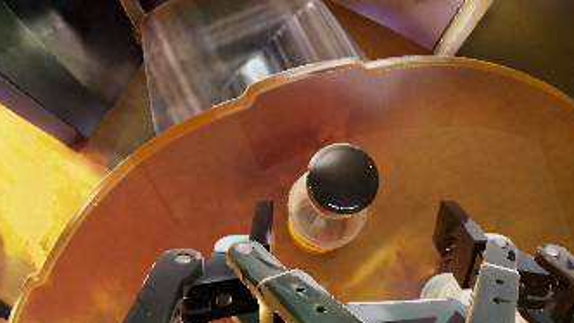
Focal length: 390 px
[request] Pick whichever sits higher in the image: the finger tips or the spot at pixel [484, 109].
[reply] the spot at pixel [484, 109]
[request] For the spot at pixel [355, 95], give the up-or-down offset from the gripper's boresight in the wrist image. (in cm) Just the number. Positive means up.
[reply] +0.8
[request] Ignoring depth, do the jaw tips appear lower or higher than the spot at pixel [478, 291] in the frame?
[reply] higher
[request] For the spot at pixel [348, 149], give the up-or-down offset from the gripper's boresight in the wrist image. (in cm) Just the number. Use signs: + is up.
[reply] +2.0
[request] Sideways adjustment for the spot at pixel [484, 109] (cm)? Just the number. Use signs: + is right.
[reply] +20.2
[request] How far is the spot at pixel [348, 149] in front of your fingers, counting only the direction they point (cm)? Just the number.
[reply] 2.9
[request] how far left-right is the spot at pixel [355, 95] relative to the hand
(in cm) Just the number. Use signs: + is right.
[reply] +4.5
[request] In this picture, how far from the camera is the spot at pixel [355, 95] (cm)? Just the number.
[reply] 41.4
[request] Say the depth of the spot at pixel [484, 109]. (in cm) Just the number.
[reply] 41.5
